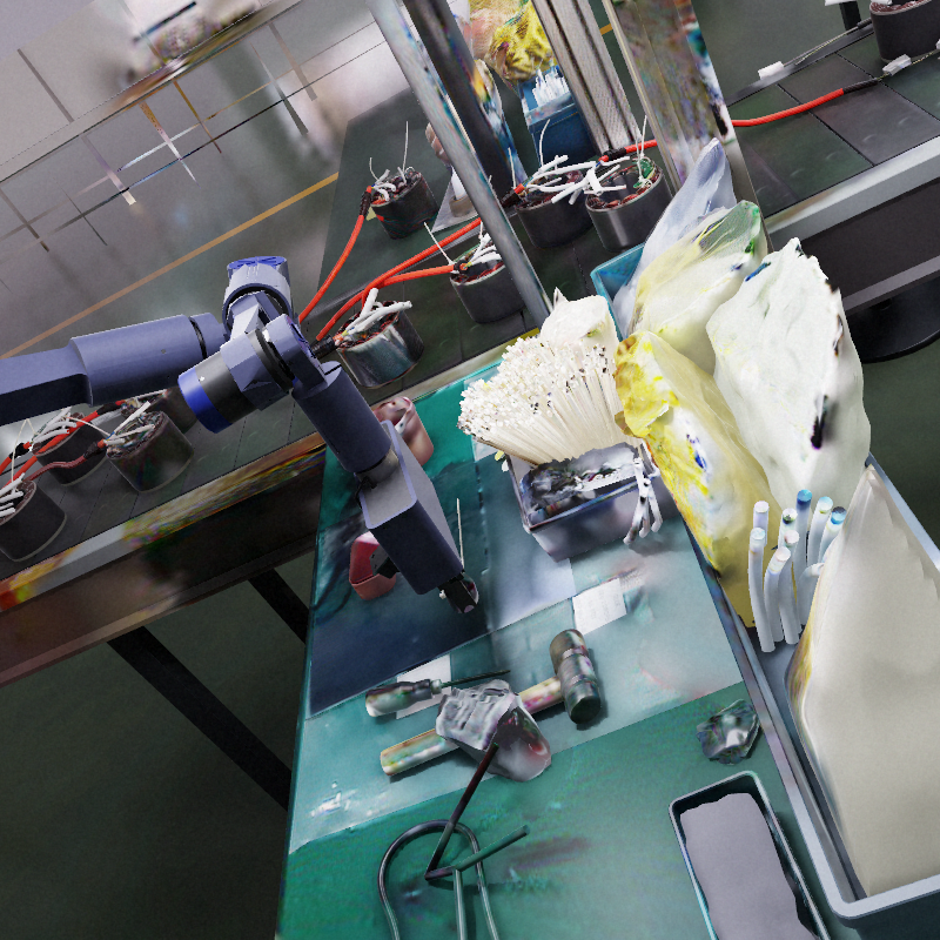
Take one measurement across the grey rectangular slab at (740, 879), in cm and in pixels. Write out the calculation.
True size: about 5.4 cm
Endpoints: (705, 894), (783, 862)
Size in the image = sqrt((783 - 705)^2 + (894 - 862)^2) = 84 px
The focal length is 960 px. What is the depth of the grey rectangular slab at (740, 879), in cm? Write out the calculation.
Distance = focal length * true size / size in the image = 960 * 5.4 / 84 = 61.7 cm
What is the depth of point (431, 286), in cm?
165.1
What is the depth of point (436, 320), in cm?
154.4
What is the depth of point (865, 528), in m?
0.573
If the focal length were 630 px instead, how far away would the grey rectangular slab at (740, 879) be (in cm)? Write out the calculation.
Distance = focal length * true size / size in the image = 630 * 5.4 / 84 = 40.5 cm
